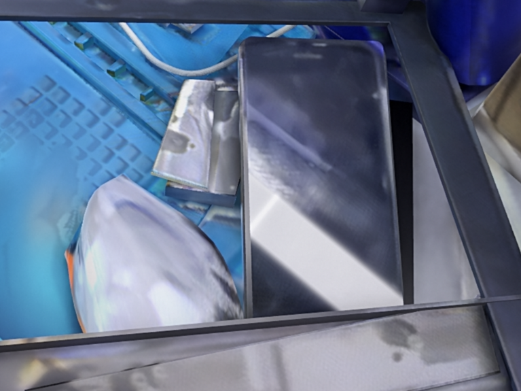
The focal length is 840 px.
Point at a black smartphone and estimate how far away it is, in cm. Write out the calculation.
Position in the image: (316, 236)
Edges: (240, 177), (394, 173)
Span in pixels = √((394 - 240)² + (177 - 173)²) = 154 px
Actual span ≈ 6.5 cm
Depth = focal length × actual span / span in pixels = 840 × 6.5 / 154 = 35.5 cm
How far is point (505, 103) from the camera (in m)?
0.373
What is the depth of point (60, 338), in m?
0.269
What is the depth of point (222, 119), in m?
0.370
